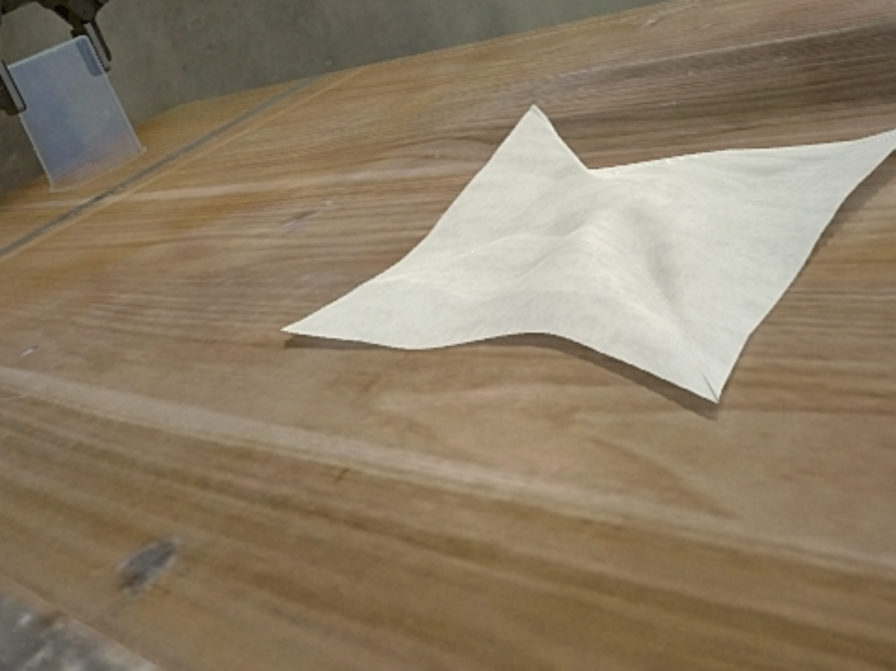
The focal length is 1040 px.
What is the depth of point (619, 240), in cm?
28.6
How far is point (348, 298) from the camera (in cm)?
33.1
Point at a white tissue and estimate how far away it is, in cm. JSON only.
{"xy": [738, 223], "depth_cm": 27.2}
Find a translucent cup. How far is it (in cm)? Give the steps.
Location: (54, 78)
Edges: (46, 49), (100, 176)
Apparent size = √((100 − 46)² + (176 − 49)²) = 138 px
Real size ≈ 9.5 cm
Depth = focal length × real size / apparent size = 1040 × 9.5 / 138 = 71.6 cm
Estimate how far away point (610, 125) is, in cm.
40.7
